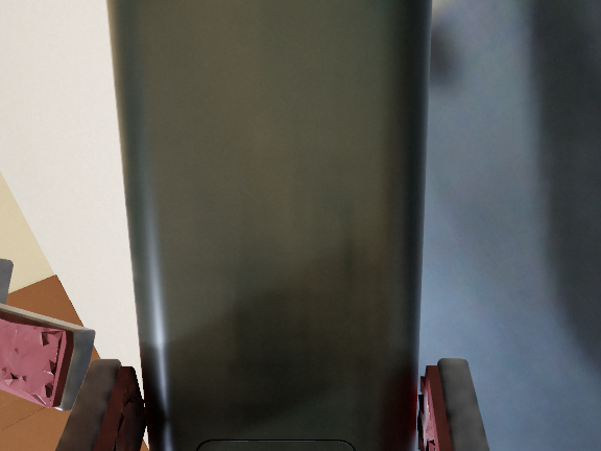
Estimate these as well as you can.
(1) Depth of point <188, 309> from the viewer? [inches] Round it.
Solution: approximately 4 in
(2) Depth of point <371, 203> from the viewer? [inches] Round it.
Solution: approximately 4 in
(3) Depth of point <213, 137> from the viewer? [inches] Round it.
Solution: approximately 4 in
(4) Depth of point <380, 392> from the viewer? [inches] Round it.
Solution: approximately 4 in
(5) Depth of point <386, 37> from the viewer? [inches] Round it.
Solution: approximately 4 in
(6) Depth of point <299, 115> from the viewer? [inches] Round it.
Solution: approximately 4 in
